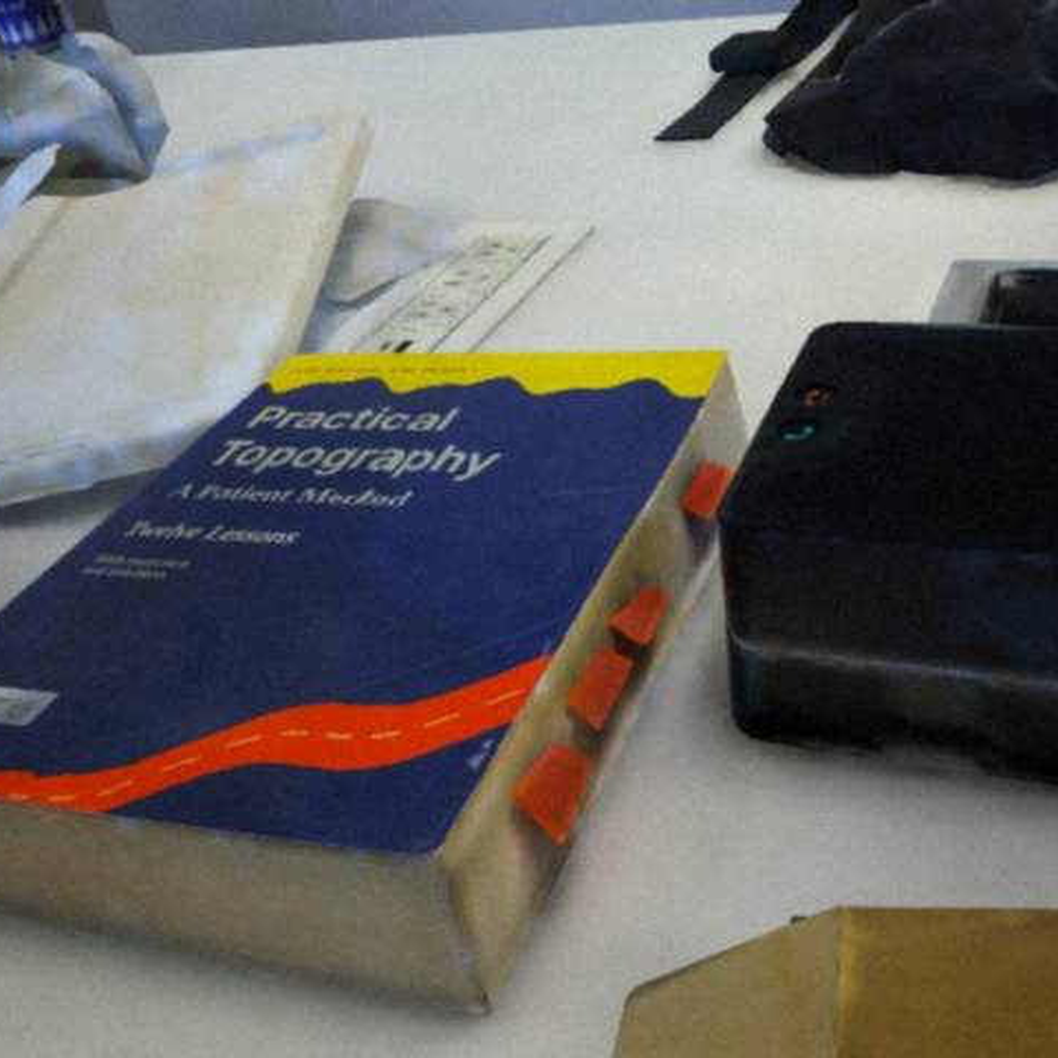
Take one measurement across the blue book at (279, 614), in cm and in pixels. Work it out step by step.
Actual size ~ 19.2 cm
Opposite edges: (51, 565), (650, 694)
Apparent size = sqrt((650 - 51)**2 + (694 - 565)**2) = 613 px
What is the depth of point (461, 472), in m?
0.415
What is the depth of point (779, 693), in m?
0.342
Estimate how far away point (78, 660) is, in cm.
35.8
